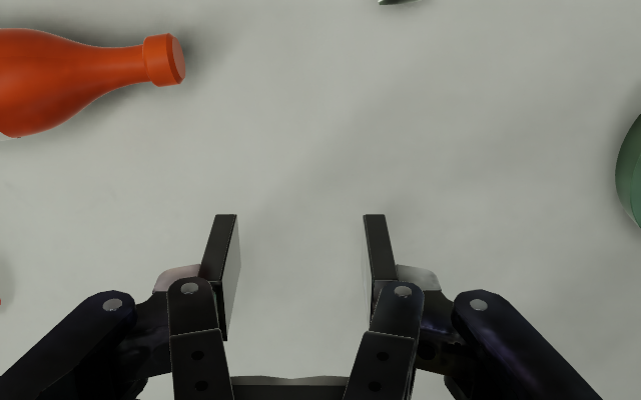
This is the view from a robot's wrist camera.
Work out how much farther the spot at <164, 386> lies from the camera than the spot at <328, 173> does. 2.2 inches
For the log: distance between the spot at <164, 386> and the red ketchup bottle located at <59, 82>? 6.5 inches
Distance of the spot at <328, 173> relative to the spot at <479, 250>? 2.9 inches
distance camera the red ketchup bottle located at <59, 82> 7.3 inches
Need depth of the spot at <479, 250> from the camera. 10.0 inches
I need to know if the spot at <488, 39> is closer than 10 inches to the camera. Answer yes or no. Yes
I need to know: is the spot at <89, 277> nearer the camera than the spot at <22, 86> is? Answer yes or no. No
